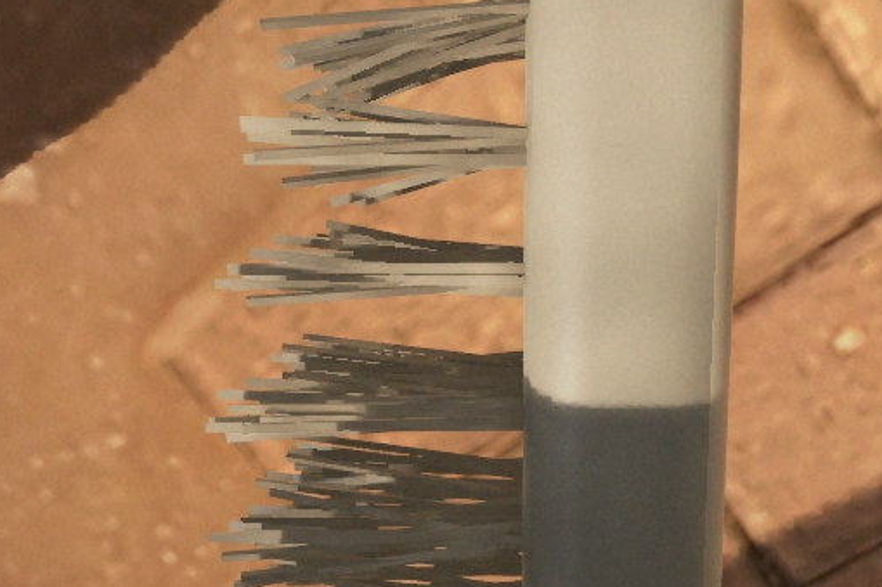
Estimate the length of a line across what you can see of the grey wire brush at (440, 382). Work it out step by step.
Real size ≈ 3.2 cm
Edge pixels: (282, 376), (729, 393)
Apparent size = √((729 - 282)² + (393 - 376)²) = 447 px
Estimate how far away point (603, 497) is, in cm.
6.8
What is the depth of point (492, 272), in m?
0.069
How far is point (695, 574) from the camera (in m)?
0.070
